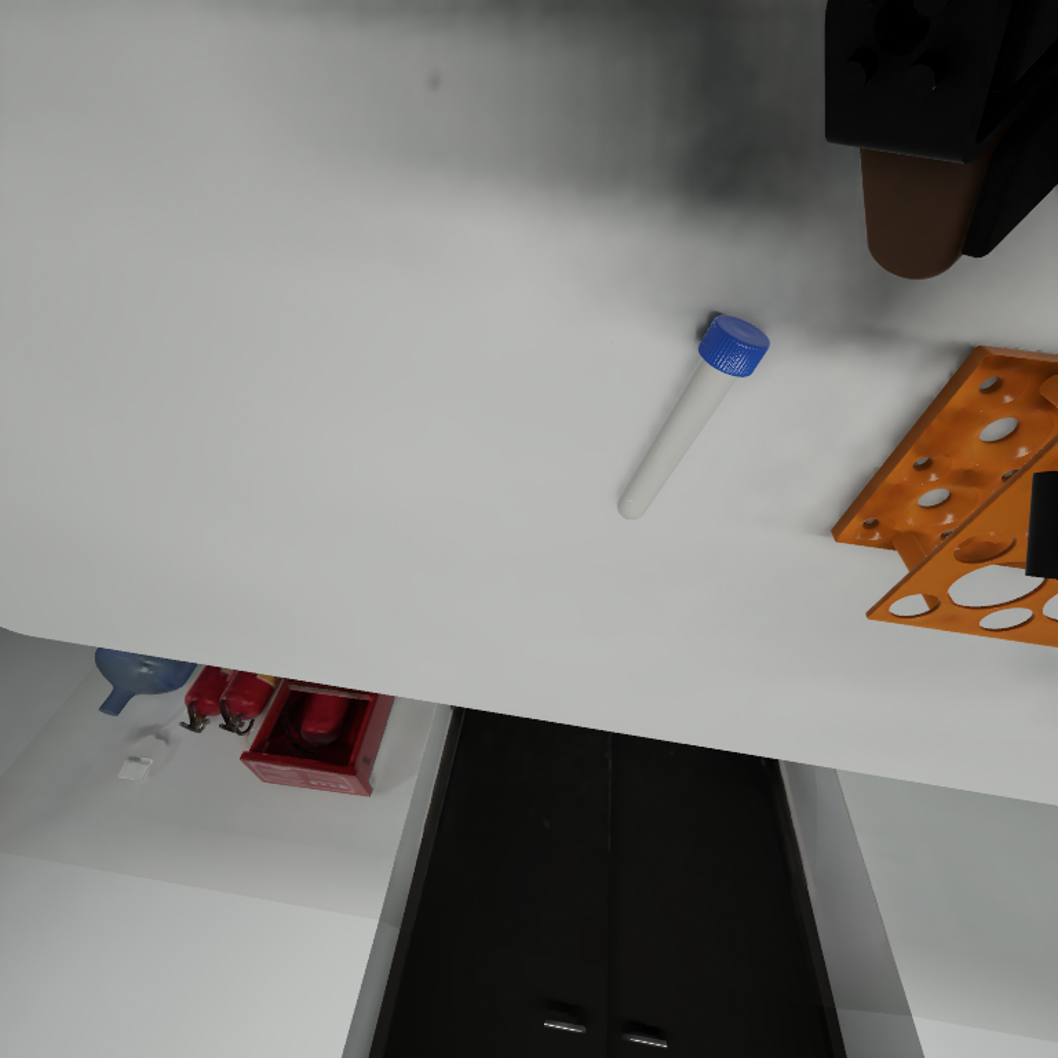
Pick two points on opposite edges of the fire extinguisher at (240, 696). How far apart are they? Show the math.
True size ≈ 13.8 cm
Edges: (225, 688), (262, 709)
Size in the image = √((262 - 225)² + (709 - 688)²) = 43 px
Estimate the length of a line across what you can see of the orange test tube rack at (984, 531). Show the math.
True size ≈ 10.0 cm
Edges: (944, 387), (944, 630)
Size in the image = 630 - 387 = 243 px
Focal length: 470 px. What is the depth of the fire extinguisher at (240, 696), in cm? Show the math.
Depth = focal length × true size / size in the image = 470 × 13.8 / 43 = 150.8 cm
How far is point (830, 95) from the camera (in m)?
0.065
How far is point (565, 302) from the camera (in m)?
0.175
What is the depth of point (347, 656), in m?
0.414
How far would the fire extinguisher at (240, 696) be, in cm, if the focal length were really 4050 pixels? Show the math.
Depth = focal length × true size / size in the image = 4050 × 13.8 / 43 = 1299.8 cm
